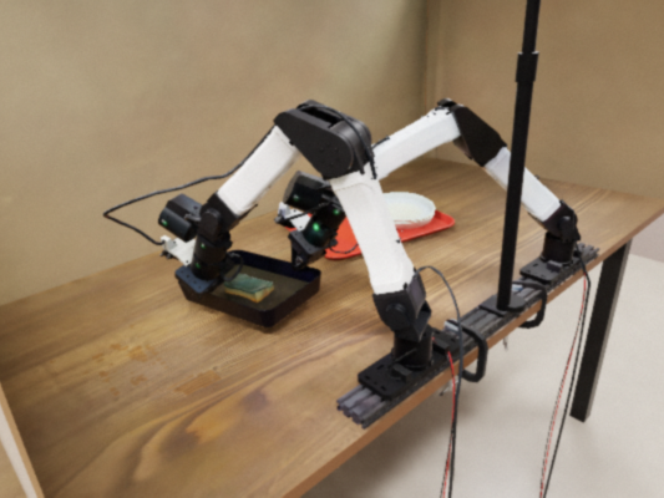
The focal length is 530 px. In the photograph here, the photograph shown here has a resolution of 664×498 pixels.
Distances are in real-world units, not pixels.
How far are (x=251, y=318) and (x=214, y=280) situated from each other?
0.323 feet

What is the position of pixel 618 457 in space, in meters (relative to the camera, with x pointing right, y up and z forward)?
(0.883, -0.643, 1.658)

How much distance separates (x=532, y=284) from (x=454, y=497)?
2.578ft

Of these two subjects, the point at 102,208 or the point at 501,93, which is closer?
the point at 102,208

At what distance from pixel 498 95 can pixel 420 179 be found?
15.09 inches

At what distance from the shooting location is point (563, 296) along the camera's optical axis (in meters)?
2.50

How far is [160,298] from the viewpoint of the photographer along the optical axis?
1.15 meters

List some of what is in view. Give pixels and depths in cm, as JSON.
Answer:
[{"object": "red tray", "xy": [437, 219], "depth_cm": 148.6}]

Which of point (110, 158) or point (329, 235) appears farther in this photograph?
point (110, 158)

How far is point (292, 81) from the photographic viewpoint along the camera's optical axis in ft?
4.93

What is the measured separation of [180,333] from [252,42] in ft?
2.58

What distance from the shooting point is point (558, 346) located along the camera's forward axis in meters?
2.17

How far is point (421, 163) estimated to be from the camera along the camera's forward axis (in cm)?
197.0

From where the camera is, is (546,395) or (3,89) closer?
(3,89)

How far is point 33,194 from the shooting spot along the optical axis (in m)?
1.12

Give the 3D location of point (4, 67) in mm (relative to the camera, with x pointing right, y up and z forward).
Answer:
(-636, 352, 1020)

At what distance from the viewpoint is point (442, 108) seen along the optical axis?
995 millimetres

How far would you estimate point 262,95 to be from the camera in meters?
1.45
